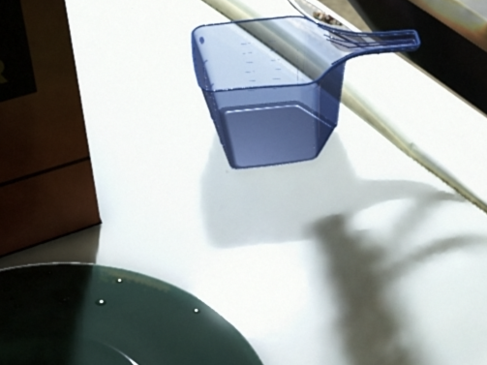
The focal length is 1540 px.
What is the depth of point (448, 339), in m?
0.791
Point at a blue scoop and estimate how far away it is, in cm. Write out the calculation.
Location: (274, 76)
Endpoints: (302, 15), (317, 157)
Apparent size = √((317 − 302)² + (157 − 15)²) = 143 px
Actual size ≈ 8.3 cm
Distance = focal length × actual size ÷ apparent size = 1540 × 8.3 ÷ 143 = 89.4 cm
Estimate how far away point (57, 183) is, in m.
0.820
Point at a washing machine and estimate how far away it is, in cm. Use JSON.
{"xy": [475, 158], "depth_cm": 94.0}
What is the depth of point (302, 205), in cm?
86.4
